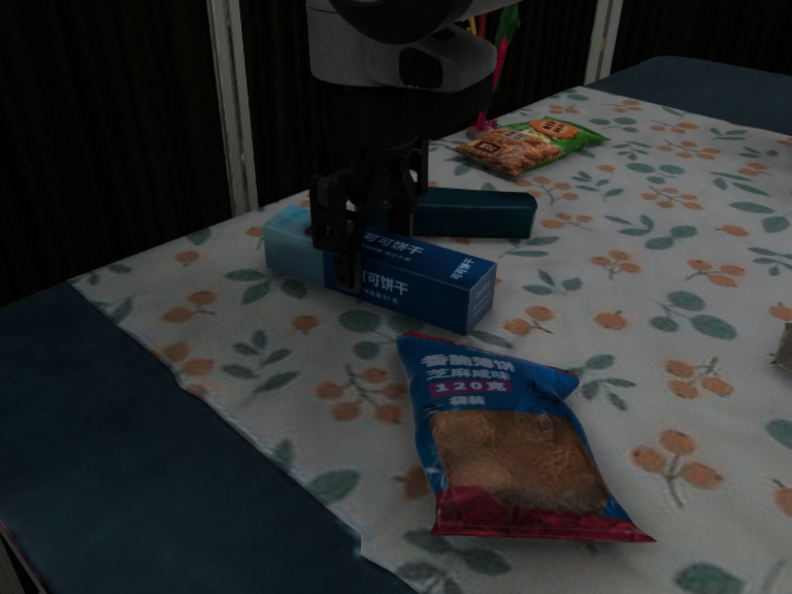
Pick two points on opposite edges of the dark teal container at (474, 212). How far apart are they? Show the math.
Physical size ≈ 5.2 cm
Edge pixels: (473, 238), (475, 189)
Size in pixels = √((475 − 473)² + (238 − 189)²) = 49 px
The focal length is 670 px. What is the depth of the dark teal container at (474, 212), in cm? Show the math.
Depth = focal length × physical size / size in pixels = 670 × 5.2 / 49 = 71.1 cm
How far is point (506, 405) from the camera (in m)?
0.405
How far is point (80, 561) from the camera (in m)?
0.358
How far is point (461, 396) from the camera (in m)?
0.412
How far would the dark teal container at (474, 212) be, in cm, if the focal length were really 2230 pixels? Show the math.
Depth = focal length × physical size / size in pixels = 2230 × 5.2 / 49 = 236.7 cm
